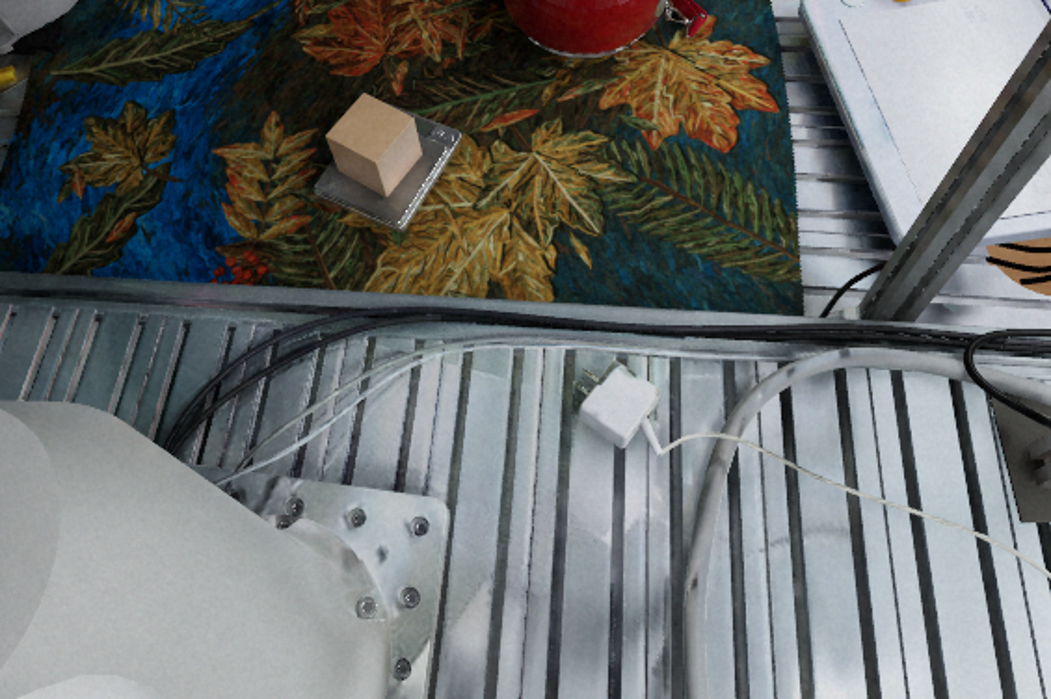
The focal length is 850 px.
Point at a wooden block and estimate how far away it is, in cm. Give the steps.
Pixel: (354, 142)
Endpoints: (342, 116), (408, 170)
Size in the image = √((408 − 342)² + (170 − 116)²) = 85 px
Real size ≈ 8.3 cm
Distance = focal length × real size ÷ size in the image = 850 × 8.3 ÷ 85 = 83.0 cm
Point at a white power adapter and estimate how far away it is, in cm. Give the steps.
Pixel: (612, 409)
Endpoints: (604, 436), (643, 378)
Size in the image = √((643 − 604)² + (436 − 378)²) = 70 px
Real size ≈ 5.1 cm
Distance = focal length × real size ÷ size in the image = 850 × 5.1 ÷ 70 = 61.9 cm
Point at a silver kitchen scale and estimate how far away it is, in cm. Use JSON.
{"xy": [333, 186], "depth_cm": 83.4}
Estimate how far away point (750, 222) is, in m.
0.79
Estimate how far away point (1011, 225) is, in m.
0.70
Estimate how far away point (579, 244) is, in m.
0.79
